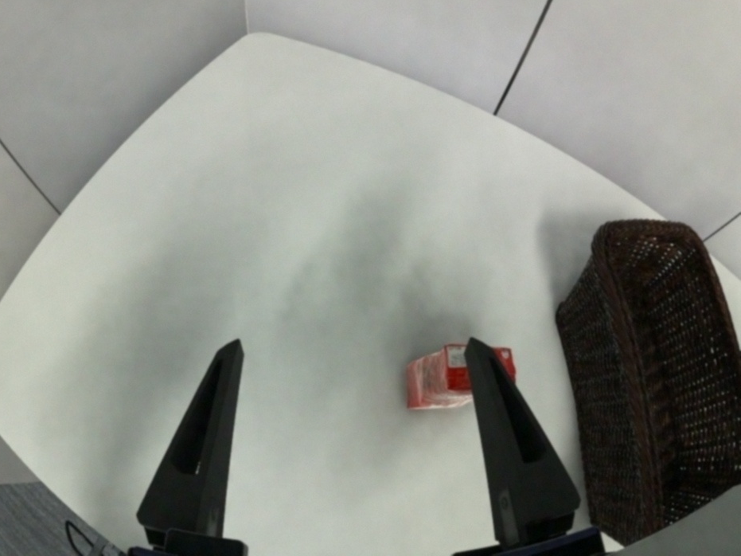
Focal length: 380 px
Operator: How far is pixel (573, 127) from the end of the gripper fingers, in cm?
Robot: 43.8 centimeters.
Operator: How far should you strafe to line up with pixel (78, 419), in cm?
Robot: 22.1 centimeters left.
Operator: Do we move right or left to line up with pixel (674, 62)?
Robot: Right.
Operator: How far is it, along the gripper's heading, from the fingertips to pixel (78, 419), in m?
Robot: 0.027 meters.
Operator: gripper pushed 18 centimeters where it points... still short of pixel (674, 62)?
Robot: Yes.
